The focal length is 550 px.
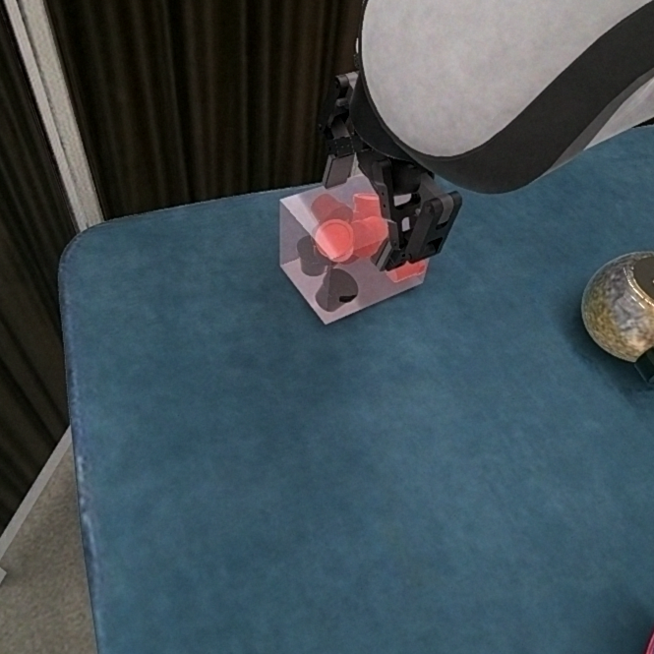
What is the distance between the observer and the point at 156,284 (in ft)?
1.640

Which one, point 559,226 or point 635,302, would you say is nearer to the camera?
point 635,302

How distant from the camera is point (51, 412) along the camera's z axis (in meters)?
1.010

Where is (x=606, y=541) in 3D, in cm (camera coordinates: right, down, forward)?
(20.1, 15.4, 41.3)

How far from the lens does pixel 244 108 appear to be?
84.9cm

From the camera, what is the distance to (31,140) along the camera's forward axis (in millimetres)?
738

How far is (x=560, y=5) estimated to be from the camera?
13.9 centimetres

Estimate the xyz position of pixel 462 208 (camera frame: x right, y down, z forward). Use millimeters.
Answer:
(147, -129, 605)

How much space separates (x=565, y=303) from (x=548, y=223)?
0.110 meters

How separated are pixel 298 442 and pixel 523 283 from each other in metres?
0.280

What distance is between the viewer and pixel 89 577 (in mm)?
360

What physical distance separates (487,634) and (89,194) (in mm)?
820

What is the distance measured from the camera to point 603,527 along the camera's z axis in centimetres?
41.8

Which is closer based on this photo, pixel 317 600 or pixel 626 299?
pixel 317 600

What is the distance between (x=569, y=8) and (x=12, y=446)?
101.5cm

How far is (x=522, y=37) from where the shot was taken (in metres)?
0.147

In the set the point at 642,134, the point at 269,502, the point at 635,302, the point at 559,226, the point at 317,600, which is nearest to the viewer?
the point at 317,600
